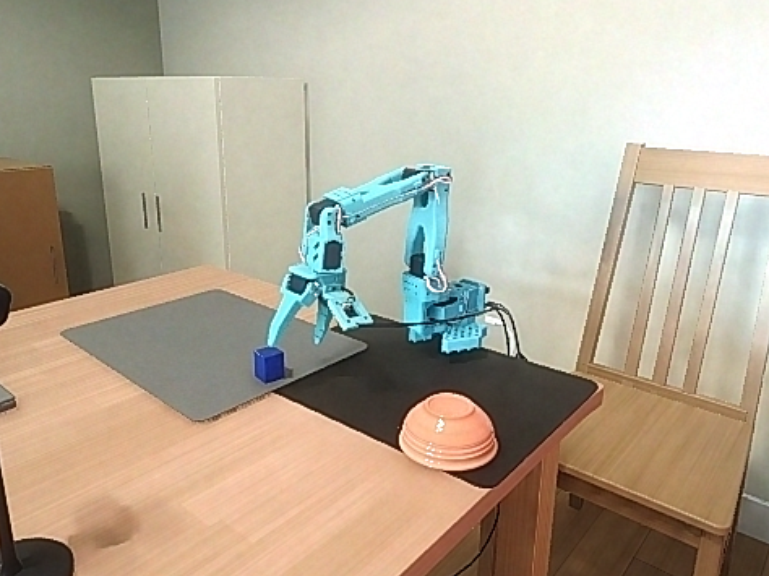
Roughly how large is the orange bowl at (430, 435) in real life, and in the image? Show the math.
True size ≈ 9.3 cm
Opposite edges: (402, 431), (493, 431)
Size in the image = 493 − 402 = 91 px
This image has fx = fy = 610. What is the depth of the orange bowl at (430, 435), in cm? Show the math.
Distance from the camera = focal length × true size ÷ size in the image = 610 × 9.3 ÷ 91 = 62.3 cm
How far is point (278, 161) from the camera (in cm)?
226.1
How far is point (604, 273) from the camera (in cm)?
148.6
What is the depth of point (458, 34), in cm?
186.5
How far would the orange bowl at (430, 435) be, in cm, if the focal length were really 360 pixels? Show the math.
Distance from the camera = focal length × true size ÷ size in the image = 360 × 9.3 ÷ 91 = 36.8 cm
